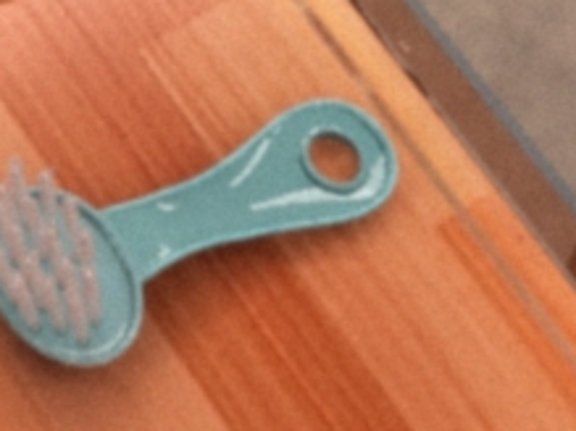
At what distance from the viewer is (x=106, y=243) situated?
1.337ft

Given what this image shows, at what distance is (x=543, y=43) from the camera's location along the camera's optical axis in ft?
3.250

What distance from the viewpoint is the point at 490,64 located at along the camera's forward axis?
38.72 inches

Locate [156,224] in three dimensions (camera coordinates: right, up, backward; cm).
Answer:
(-2.7, -0.2, -41.0)

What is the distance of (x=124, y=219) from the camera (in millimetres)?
409

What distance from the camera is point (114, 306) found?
0.402 m

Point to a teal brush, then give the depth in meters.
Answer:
[61,303], 0.401 meters

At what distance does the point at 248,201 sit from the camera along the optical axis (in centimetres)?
42.2

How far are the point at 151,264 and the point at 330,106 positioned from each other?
5.9 centimetres

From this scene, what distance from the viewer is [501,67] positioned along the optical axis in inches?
38.71

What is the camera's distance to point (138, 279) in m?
0.402

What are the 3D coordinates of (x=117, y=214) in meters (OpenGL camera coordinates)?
(-0.036, 0.000, -0.409)
